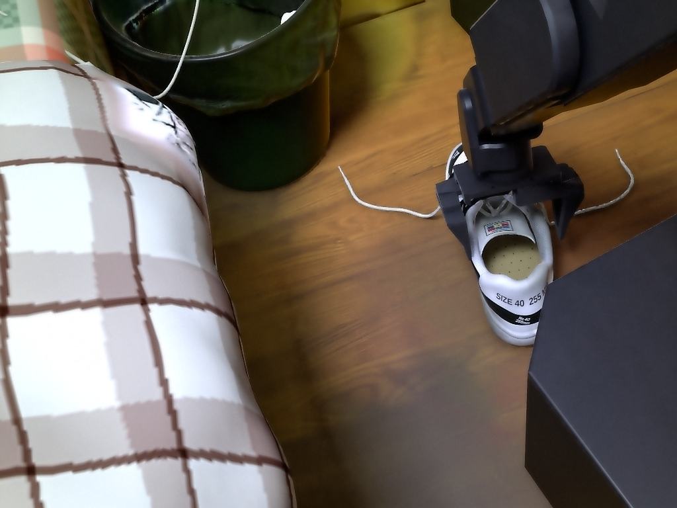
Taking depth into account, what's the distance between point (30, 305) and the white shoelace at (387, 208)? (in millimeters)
684 millimeters

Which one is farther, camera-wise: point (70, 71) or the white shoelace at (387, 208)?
the white shoelace at (387, 208)

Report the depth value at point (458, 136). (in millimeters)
1236 millimeters

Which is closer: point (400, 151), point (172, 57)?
point (172, 57)

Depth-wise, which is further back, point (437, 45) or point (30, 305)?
point (437, 45)

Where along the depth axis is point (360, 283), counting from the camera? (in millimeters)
1128 millimeters

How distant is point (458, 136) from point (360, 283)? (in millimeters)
258 millimeters

